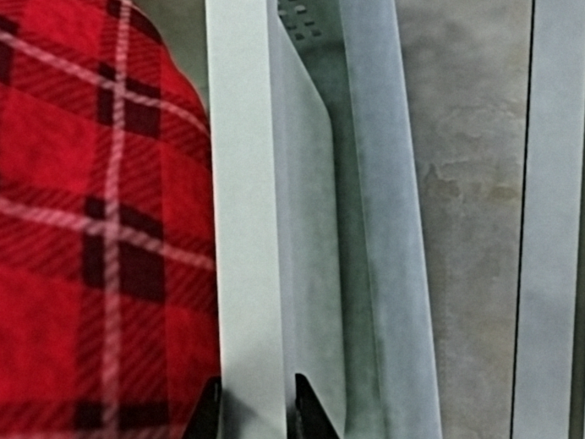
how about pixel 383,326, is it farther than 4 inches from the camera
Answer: Yep
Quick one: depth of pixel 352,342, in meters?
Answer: 0.265
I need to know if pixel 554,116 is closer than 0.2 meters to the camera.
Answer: Nope
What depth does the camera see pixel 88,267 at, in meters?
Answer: 0.081
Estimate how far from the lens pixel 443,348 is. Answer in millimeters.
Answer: 285
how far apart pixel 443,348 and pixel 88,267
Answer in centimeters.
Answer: 25.2
